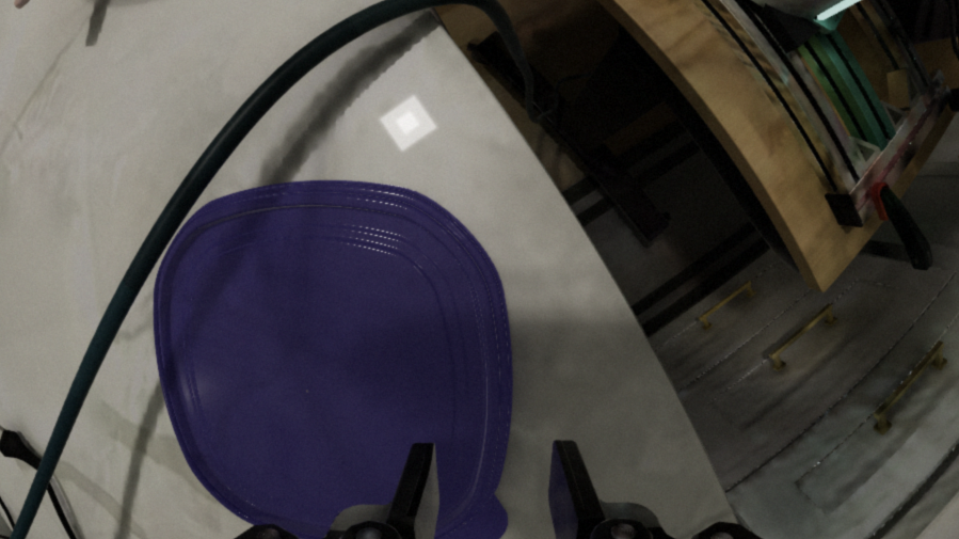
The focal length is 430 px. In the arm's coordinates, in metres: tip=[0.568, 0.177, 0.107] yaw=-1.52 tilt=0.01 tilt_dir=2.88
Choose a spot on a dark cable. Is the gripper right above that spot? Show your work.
Dark cable: pixel (133, 280)
Spot straight below the gripper: (492, 399)
Offset right in the picture ≈ -0.128 m
Offset up in the picture ≈ 0.054 m
Picture right, in the arm's axes = (cos(yaw), sin(yaw)) = (cos(-1.52), sin(-1.52)) = (0.051, -0.999)
Picture up, in the arm's axes = (-sin(yaw), cos(yaw)) = (0.999, 0.051)
Move = offset right · picture right + offset up · picture up = -0.128 · (0.051, -0.999) + 0.054 · (0.999, 0.051) = (0.047, 0.131) m
New position = tip + move = (0.568, 0.177) + (0.047, 0.131) = (0.615, 0.308) m
Distance to move = √(0.047² + 0.131²) = 0.139 m
Lined up (within 0.02 m)? 0.139 ≥ 0.02, so no
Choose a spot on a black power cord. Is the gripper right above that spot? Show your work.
Black power cord: pixel (70, 536)
Spot straight below the gripper: (492, 399)
Offset right in the picture ≈ -0.341 m
Offset up in the picture ≈ -0.153 m
Picture right, in the arm's axes = (cos(yaw), sin(yaw)) = (cos(-1.52), sin(-1.52)) = (0.051, -0.999)
Picture up, in the arm's axes = (-sin(yaw), cos(yaw)) = (0.999, 0.051)
Move = offset right · picture right + offset up · picture up = -0.341 · (0.051, -0.999) + (-0.153) · (0.999, 0.051) = (-0.170, 0.333) m
New position = tip + move = (0.568, 0.177) + (-0.170, 0.333) = (0.398, 0.510) m
Distance to move = √((-0.170)² + 0.333²) = 0.374 m
Lined up (within 0.02 m)? 0.374 ≥ 0.02, so no
